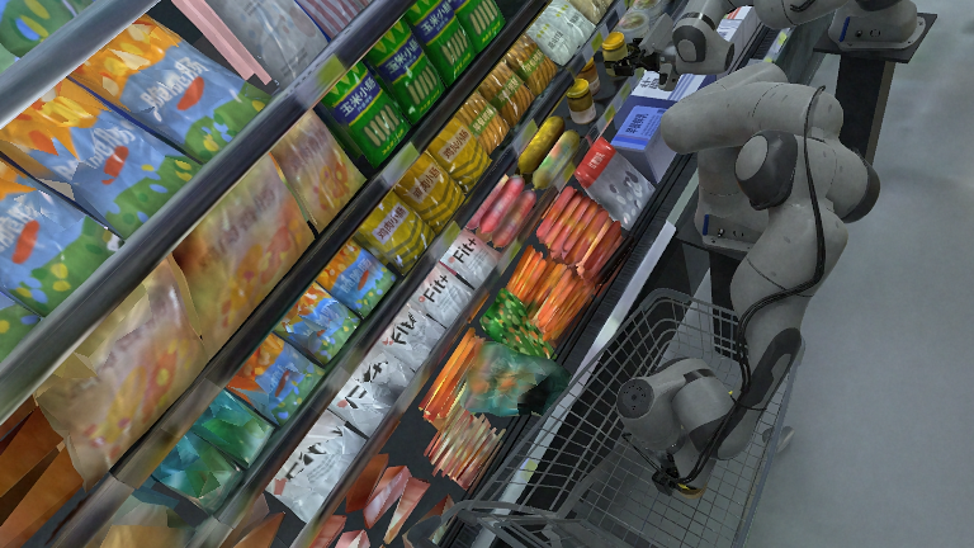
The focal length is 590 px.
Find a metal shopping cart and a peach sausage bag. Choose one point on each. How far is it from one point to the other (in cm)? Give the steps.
Metal shopping cart: pixel (556, 528), depth ≈ 111.5 cm
Peach sausage bag: pixel (327, 194), depth ≈ 101.7 cm
Offset in the image plane ≈ 73.4 cm
Depth offset = 111.5 - 101.7 = 9.8 cm
Straight-line distance = √(offset in the image plane² + depth offset²) = √(73.4² + 9.8²) = 74.1 cm
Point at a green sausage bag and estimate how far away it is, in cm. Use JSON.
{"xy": [363, 113], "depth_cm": 103.6}
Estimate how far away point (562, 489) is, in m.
1.331
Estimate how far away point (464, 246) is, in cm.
145.1
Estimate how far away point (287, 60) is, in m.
0.888
